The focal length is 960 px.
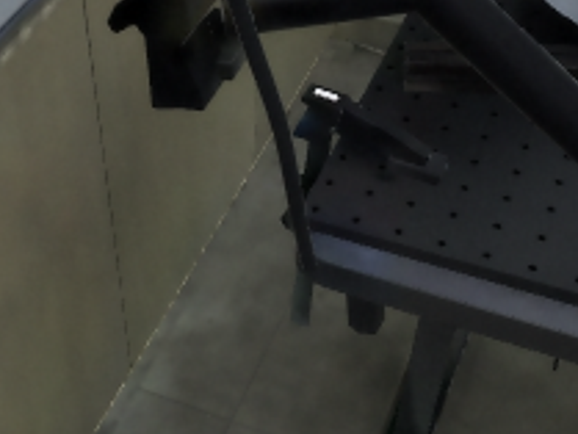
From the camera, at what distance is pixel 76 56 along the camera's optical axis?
0.941m

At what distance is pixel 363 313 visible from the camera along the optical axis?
0.834 m

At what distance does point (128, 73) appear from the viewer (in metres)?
1.070

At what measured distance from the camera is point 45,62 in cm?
88.6

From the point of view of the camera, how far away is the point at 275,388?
1.513m

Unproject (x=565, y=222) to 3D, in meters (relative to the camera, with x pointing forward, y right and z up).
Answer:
(0.684, 0.185, -0.005)

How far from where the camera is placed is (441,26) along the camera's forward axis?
1.619ft

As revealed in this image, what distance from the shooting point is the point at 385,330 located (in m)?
1.609

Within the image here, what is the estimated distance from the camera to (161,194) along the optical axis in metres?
1.270

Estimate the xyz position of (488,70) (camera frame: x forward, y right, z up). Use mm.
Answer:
(500, 96, 71)

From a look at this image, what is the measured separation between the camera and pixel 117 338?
1250 mm

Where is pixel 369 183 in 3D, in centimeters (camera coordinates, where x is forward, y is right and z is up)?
(70.5, 5.5, 2.3)

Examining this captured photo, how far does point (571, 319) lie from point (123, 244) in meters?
0.668
